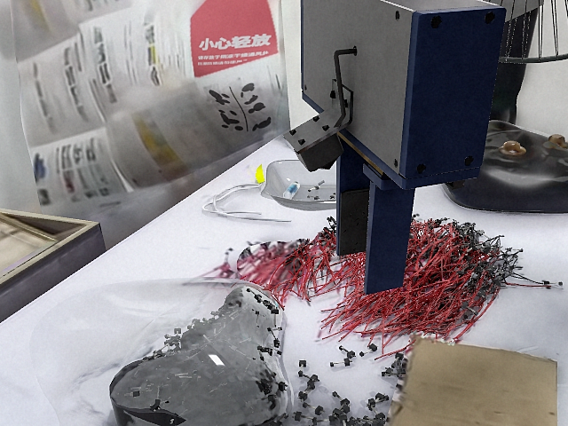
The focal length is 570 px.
how far is it the loose black components at pixel (343, 419) to the black fan at pixel (526, 174) 44 centimeters.
how far is it the surface at (300, 146) to the surface at (453, 86) 10 centimeters.
how far is it the surface at (457, 47) to the surface at (372, 243) 14 centimeters.
how far is it the surface at (424, 412) to the surface at (32, 248) 76 centimeters.
Compared with the black fan at pixel (526, 174), is the loose black components at pixel (343, 419) closer to the camera? True or false? True.
When you look at this photo, can you tell me which of the two, the surface at (467, 56) or the surface at (424, 412), is positioned farther away from the camera that took it? The surface at (424, 412).
What depth would a depth sensor at the camera report for the surface at (372, 243)? 35 centimeters.
